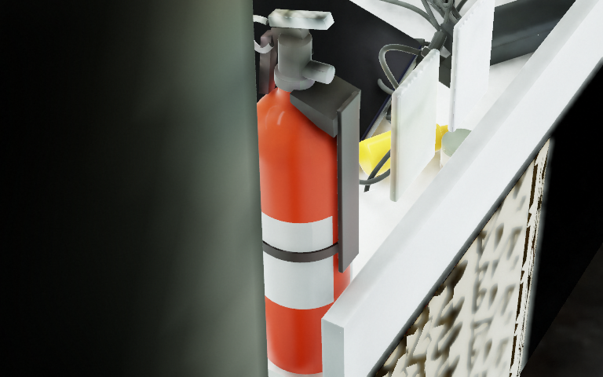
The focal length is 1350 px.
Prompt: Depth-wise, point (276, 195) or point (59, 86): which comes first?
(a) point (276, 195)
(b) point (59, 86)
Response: (b) point (59, 86)

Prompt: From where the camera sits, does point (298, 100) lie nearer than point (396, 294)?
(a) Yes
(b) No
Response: (a) Yes

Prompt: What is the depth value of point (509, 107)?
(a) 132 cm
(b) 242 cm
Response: (a) 132 cm

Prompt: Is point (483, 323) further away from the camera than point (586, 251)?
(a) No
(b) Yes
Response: (a) No

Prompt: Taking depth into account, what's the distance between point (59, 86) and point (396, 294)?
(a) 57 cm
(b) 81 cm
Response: (a) 57 cm

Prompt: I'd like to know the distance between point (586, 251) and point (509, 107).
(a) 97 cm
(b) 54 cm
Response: (a) 97 cm

